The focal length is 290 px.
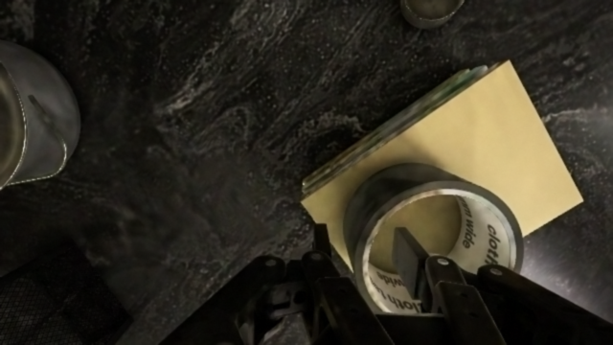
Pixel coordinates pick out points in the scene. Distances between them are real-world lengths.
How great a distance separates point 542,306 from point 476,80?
0.453ft

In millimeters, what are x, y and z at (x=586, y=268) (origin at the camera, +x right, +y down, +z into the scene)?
(260, 89, 273)

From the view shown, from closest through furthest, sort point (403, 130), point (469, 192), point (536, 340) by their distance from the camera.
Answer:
1. point (536, 340)
2. point (469, 192)
3. point (403, 130)

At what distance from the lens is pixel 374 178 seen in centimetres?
18.3

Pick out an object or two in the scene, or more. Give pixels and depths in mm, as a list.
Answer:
- grey pot [42,152]: 215 mm

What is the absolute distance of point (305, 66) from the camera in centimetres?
23.5

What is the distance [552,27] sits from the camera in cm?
22.9

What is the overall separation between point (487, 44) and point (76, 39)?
32.3 centimetres

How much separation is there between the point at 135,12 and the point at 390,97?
8.28 inches

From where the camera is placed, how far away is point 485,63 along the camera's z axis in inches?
9.23

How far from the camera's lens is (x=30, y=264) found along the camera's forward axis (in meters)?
0.223

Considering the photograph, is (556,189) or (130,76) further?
(130,76)

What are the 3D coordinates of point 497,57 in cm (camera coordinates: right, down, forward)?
(15.2, -9.1, 23.4)

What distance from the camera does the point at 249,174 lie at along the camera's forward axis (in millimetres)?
254

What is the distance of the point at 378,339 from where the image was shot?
7.3cm

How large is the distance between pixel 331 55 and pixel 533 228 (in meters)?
0.192

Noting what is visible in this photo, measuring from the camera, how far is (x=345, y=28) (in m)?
0.229

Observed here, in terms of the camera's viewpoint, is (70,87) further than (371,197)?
Yes
